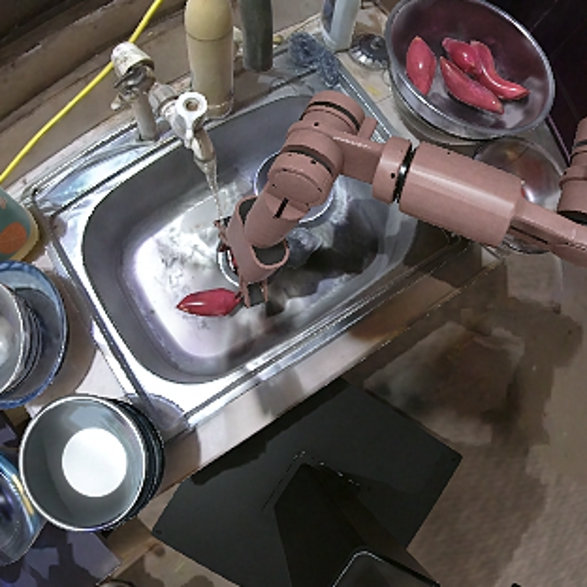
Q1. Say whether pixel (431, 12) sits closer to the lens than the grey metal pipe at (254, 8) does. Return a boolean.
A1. false

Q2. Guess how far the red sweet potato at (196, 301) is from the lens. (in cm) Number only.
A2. 73.6

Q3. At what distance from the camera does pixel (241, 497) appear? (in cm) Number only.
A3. 104.2

